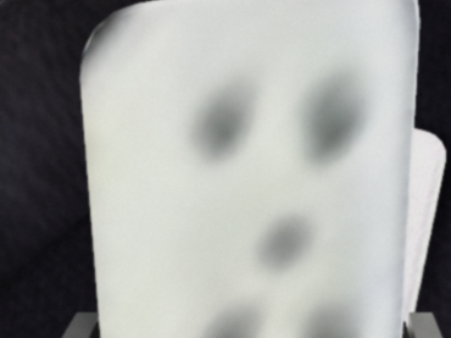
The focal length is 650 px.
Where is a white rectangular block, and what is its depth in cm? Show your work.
Position in the image: (210, 308)
Edges: (95, 275), (404, 293)
Span in the image = sqrt((404 - 95)^2 + (293 - 275)^2) = 310 px
Physical span: about 4.9 cm
Depth = focal length * physical span / span in the image = 650 * 4.9 / 310 = 10.3 cm
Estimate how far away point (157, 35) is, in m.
0.09
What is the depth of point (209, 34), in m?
0.09
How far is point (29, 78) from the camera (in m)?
0.18
